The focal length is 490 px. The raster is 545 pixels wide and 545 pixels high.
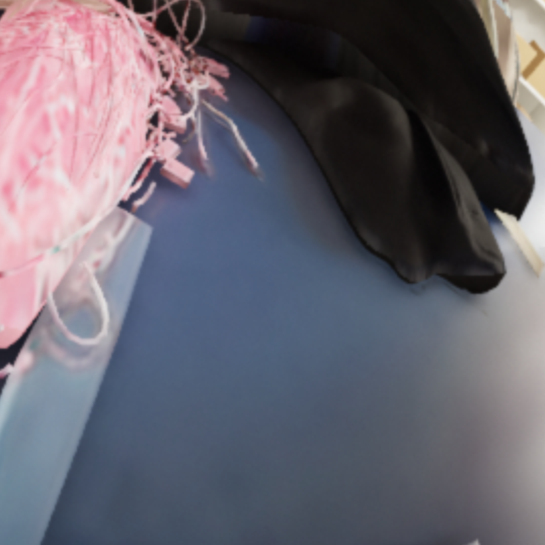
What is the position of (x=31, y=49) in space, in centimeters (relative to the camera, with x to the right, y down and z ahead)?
(-5.7, -5.3, 9.9)

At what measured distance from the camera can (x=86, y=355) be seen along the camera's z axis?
4.16 inches

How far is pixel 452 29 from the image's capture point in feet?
0.869

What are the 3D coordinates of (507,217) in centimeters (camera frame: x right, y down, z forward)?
(15.8, -2.8, 30.5)

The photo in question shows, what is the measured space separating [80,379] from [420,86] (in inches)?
8.67

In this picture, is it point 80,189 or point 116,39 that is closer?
point 80,189

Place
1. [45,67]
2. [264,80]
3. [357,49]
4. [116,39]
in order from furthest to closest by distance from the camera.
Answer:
1. [357,49]
2. [264,80]
3. [116,39]
4. [45,67]

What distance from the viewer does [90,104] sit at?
11.3cm

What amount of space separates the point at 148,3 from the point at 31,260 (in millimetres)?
154

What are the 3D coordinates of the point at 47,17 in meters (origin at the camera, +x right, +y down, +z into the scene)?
(-0.064, -0.075, 0.119)

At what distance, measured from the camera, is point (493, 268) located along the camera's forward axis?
22.2cm

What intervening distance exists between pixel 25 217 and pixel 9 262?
0.034 feet

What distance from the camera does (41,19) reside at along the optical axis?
12.0 cm

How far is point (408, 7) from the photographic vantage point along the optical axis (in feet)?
0.822

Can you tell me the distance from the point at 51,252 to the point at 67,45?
0.059 meters

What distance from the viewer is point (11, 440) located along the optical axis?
8.6 cm

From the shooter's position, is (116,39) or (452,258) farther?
(452,258)

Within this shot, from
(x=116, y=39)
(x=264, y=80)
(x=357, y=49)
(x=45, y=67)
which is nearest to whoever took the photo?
(x=45, y=67)

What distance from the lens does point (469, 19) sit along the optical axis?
27.5 centimetres

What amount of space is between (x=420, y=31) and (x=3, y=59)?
23.1 cm

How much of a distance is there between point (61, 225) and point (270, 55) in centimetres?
16.2

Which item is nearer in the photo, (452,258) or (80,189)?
(80,189)

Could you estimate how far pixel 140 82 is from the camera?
14.8 centimetres
